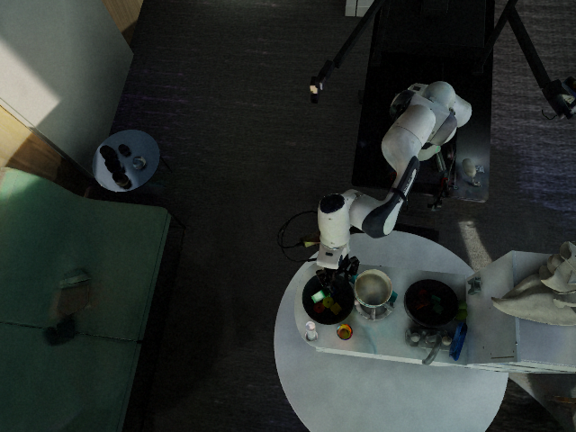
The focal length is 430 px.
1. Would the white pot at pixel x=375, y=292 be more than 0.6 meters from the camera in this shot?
yes
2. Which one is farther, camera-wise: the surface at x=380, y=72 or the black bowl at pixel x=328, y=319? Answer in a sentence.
Comparing the surface at x=380, y=72 with the black bowl at pixel x=328, y=319, the object at greater depth is the surface at x=380, y=72.
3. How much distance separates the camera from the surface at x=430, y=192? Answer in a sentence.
The estimated depth of the surface at x=430, y=192 from the camera is 1.91 meters.
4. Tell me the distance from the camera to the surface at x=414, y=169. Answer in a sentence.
The photo places the surface at x=414, y=169 at a depth of 1.20 meters.
